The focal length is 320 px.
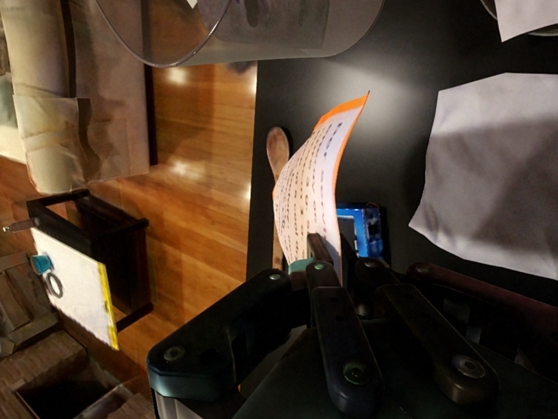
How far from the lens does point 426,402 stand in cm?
7.0

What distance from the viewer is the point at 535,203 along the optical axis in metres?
0.39

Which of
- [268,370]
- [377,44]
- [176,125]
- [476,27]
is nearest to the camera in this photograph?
[476,27]

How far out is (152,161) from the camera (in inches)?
75.55

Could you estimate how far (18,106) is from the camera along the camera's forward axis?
1.36 metres

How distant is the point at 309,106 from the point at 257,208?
0.743 ft

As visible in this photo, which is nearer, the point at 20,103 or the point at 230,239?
the point at 20,103

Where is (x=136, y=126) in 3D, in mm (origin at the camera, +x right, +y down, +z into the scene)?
(-794, -460, 1743)

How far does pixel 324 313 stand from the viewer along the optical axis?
0.295 feet

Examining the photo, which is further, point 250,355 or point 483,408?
point 250,355

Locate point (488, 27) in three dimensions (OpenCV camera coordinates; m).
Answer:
(0.247, -0.214, 0.373)

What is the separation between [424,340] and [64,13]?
70.43 inches

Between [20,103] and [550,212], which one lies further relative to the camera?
[20,103]

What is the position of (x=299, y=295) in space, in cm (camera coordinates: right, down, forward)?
(0.8, 3.2, 11.8)

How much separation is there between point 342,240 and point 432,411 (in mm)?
94

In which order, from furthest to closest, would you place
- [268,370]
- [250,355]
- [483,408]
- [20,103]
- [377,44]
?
1. [20,103]
2. [268,370]
3. [377,44]
4. [250,355]
5. [483,408]

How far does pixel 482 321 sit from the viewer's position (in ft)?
0.34

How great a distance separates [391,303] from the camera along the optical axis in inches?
3.80

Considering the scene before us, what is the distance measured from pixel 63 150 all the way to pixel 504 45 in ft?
5.37

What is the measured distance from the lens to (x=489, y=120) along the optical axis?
39.1cm

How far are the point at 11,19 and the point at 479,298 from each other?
178.2 cm

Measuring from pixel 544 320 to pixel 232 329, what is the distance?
9.0 centimetres

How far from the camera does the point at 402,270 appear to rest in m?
0.51
